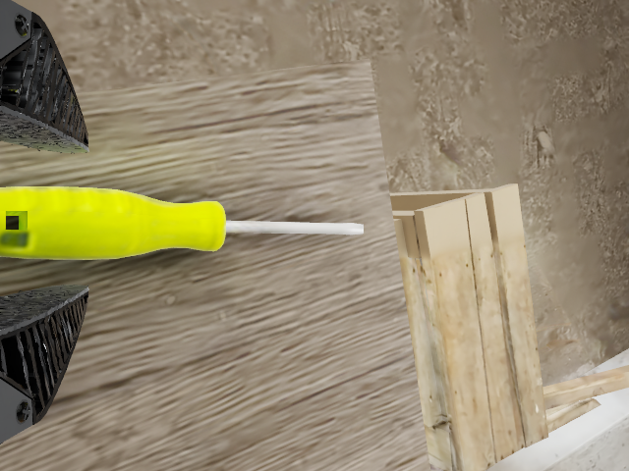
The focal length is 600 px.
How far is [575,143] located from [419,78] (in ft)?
1.774

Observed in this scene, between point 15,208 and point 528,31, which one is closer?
point 15,208

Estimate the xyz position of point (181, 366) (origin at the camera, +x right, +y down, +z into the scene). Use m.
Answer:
(-0.057, 0.056, 0.258)

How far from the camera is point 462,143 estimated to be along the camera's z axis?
136.4 cm

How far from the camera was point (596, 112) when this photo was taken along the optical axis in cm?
160.5

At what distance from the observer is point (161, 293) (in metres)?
0.252

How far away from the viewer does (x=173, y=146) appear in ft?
0.830

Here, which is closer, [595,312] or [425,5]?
[425,5]

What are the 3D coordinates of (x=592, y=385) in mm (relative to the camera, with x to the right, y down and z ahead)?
(467, 252, 1008)

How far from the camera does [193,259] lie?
0.850ft

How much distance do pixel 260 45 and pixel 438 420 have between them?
716mm

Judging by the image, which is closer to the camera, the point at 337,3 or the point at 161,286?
the point at 161,286

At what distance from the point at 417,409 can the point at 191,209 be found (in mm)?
173

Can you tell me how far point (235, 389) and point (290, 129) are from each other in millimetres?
122

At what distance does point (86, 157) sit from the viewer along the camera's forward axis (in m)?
0.236

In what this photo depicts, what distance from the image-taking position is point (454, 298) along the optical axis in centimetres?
82.0

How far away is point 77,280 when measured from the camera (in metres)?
0.235
